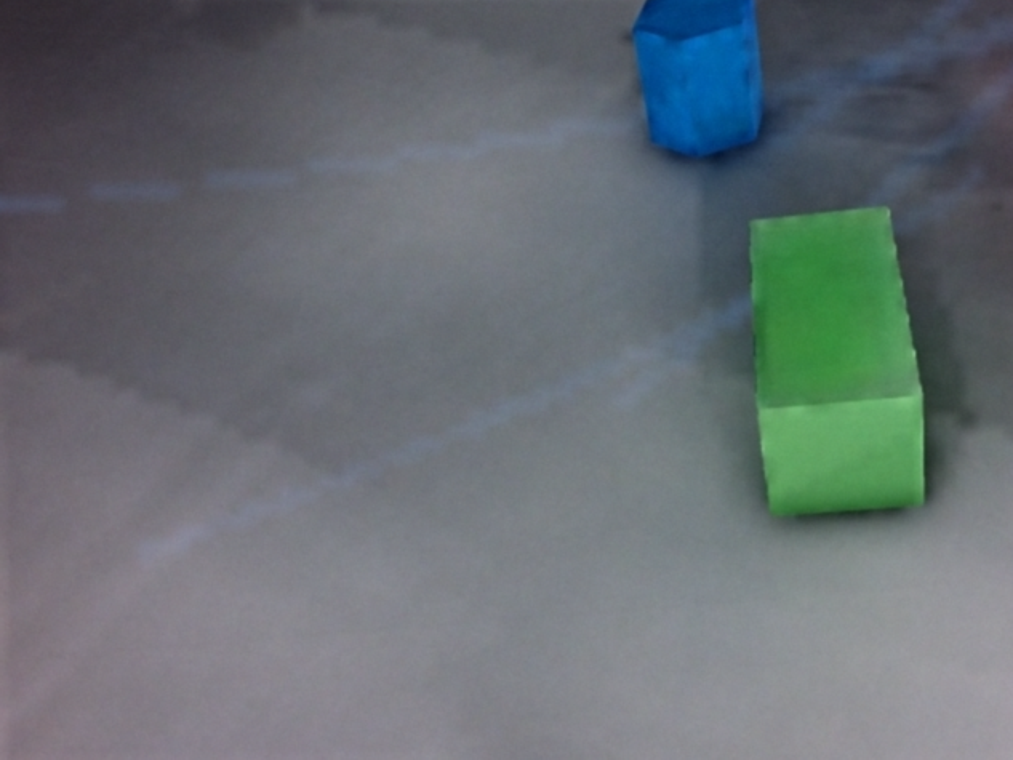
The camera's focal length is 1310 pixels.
The green rectangular block @ x=807, y=378 is approximately 0.03 m in width.
The camera's distance to the green rectangular block @ x=807, y=378 comes out to 0.24 m.
The depth of the small blue block @ x=679, y=64 is 0.34 m.
